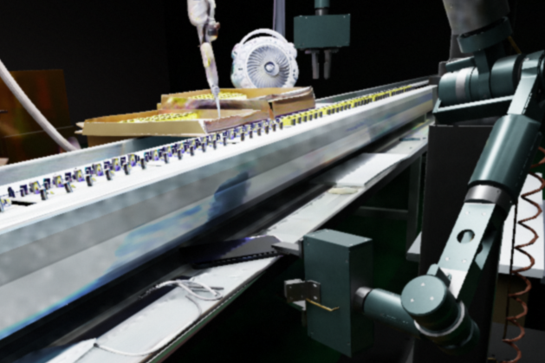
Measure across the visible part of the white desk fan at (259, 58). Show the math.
True span ~ 25.5 cm
Edge pixels: (232, 58), (294, 58)
Apparent span = 294 - 232 = 62 px
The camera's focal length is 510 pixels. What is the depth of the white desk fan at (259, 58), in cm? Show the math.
Distance = focal length * true span / apparent span = 510 * 25.5 / 62 = 209.8 cm
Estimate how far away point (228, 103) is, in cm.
130.1
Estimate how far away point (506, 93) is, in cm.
63.5
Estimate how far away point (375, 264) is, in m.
2.42
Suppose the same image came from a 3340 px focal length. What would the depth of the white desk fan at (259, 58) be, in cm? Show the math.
Distance = focal length * true span / apparent span = 3340 * 25.5 / 62 = 1373.7 cm
